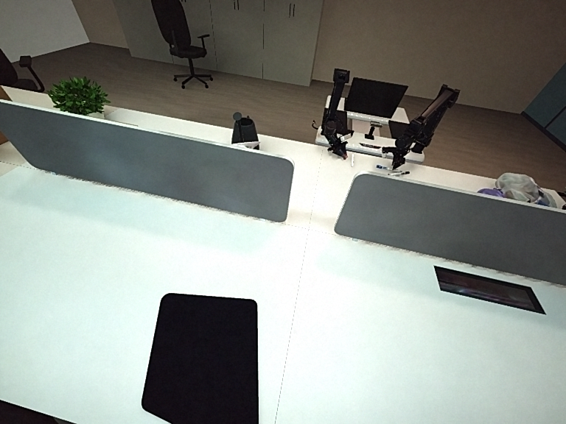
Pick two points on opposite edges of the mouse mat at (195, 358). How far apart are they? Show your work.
Real span ≈ 29.2 cm
Edges: (149, 358), (257, 358)
Apparent span = 257 - 149 = 108 px
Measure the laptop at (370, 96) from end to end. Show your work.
Real span ≈ 37.5 cm
Edges: (348, 93), (399, 102)
Apparent span = sqrt((399 - 348)^2 + (102 - 93)^2) = 52 px
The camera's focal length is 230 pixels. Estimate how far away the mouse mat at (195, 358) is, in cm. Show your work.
Depth = focal length * real span / apparent span = 230 * 29.2 / 108 = 62.2 cm
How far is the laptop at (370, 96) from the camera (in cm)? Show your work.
Depth = focal length * real span / apparent span = 230 * 37.5 / 52 = 165.9 cm
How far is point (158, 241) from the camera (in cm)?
87.2
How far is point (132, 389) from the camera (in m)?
0.575
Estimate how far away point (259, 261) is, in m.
0.850
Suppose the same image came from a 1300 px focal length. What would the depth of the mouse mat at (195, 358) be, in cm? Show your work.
Depth = focal length * real span / apparent span = 1300 * 29.2 / 108 = 351.5 cm
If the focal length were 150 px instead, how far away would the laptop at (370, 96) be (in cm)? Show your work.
Depth = focal length * real span / apparent span = 150 * 37.5 / 52 = 108.2 cm
